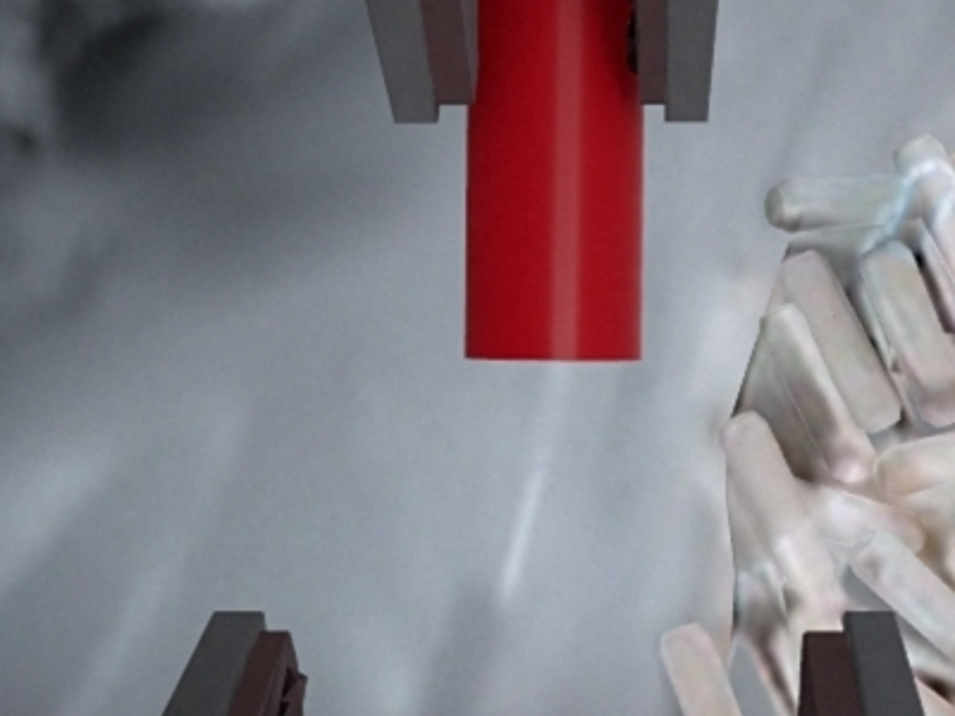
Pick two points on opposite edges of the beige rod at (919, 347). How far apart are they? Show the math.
Actual size ≈ 3.3 cm
Opposite edges: (878, 244), (950, 424)
Size in pixels = √((950 - 878)² + (424 - 244)²) = 194 px
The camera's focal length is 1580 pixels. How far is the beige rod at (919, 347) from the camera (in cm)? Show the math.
Depth = focal length · actual size / size in pixels = 1580 · 3.3 / 194 = 26.9 cm
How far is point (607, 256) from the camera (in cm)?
13.0
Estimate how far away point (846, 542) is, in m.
0.274
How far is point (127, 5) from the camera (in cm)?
23.5
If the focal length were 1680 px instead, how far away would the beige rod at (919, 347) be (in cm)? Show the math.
Depth = focal length · actual size / size in pixels = 1680 · 3.3 / 194 = 28.6 cm
